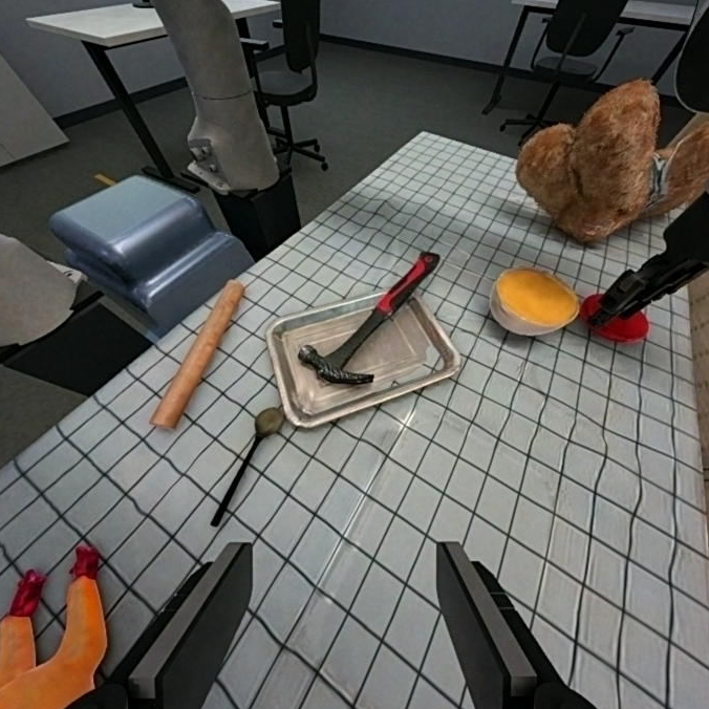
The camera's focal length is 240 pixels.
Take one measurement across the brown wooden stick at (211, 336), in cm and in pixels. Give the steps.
True size ≈ 23.5 cm
Edge pixels: (161, 426), (241, 283)
Apparent size = √((241 - 161)² + (426 - 283)²) = 164 px
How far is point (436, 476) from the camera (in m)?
0.276
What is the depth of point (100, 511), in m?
0.252
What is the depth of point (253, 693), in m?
0.193
